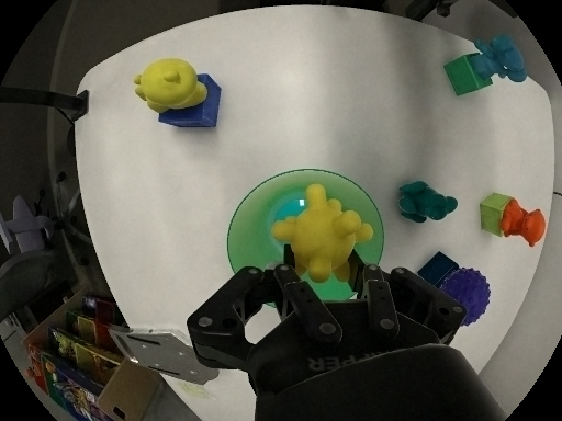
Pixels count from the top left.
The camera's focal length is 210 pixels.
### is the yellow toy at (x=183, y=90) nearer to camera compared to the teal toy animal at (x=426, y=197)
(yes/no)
Yes.

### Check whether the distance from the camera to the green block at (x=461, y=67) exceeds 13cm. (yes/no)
Yes.

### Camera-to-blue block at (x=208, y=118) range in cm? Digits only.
21.1

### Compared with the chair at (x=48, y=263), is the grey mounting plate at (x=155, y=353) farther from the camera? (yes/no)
No.

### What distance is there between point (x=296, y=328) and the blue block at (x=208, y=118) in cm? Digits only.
21.9

